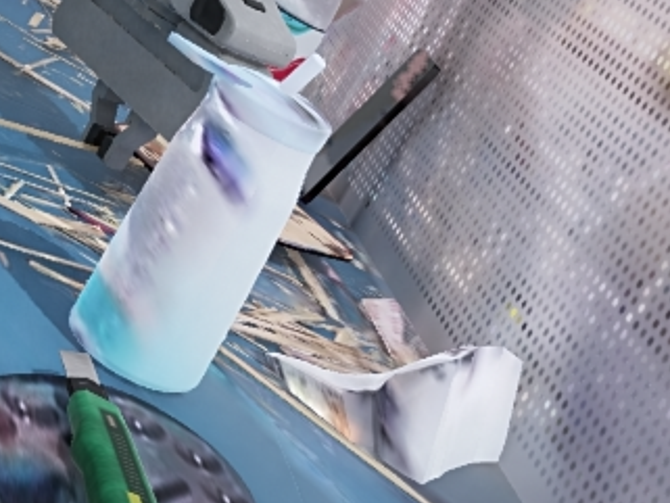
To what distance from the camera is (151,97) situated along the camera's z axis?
108.6cm

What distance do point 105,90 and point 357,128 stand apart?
0.339 m

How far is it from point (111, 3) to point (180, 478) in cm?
47.8

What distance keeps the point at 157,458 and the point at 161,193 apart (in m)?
0.147

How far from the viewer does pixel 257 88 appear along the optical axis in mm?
821

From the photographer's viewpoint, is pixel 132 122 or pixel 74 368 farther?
pixel 132 122

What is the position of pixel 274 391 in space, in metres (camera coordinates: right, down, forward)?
(-0.036, 0.082, 0.950)

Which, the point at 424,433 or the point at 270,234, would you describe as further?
the point at 424,433

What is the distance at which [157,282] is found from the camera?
0.832 metres

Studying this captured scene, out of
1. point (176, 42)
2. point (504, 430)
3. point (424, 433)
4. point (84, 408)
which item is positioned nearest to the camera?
point (84, 408)

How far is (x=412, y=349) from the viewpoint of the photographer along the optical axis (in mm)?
1151

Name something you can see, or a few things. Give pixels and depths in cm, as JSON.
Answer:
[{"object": "crumpled white paper", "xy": [391, 416], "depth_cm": 94.9}, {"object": "white bottle", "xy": [188, 218], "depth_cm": 82.5}]

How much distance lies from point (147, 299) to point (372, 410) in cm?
18.5

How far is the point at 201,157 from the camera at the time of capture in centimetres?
82.3

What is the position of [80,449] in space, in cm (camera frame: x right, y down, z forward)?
(-11.1, 8.6, 70.0)

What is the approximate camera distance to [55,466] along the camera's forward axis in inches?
27.46

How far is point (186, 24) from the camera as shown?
1.063m

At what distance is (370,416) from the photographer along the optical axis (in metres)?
0.956
